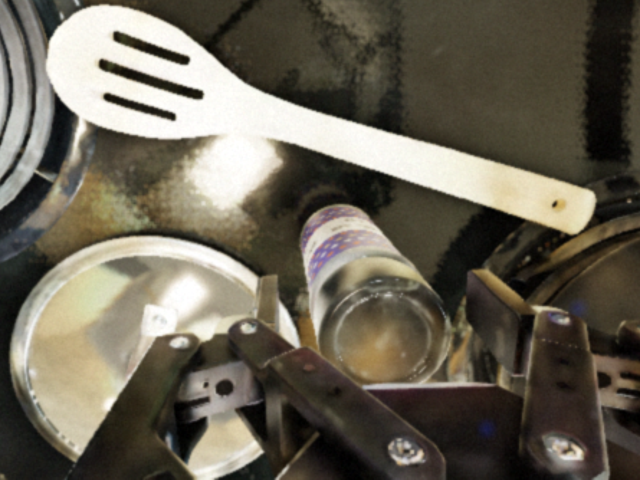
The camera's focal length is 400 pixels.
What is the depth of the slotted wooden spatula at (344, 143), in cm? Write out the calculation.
True span ≈ 30.1 cm
Edge pixels: (49, 45), (586, 224)
Span in pixels = √((586 − 49)² + (224 − 45)²) = 566 px
Distance from the camera = focal length × true span ÷ span in pixels = 400 × 30.1 ÷ 566 = 21.3 cm
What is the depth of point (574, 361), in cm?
8.7
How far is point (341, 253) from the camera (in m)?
0.153
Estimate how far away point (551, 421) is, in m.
0.071
